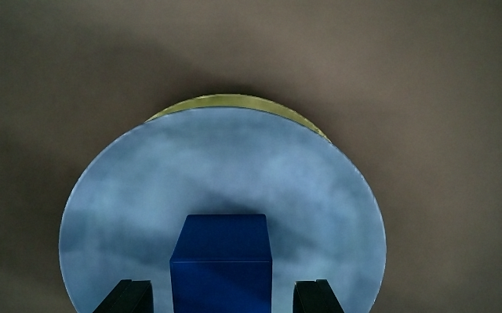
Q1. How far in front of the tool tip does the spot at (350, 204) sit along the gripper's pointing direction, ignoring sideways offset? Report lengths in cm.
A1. 2.2 centimetres.

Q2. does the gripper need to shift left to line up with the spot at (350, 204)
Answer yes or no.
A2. No.

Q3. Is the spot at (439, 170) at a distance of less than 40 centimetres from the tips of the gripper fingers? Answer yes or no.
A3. Yes.

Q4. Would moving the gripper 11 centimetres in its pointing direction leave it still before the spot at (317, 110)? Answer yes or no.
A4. No.

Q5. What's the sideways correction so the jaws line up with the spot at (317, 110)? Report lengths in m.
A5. 0.064 metres right.

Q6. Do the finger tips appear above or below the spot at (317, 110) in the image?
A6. Below.

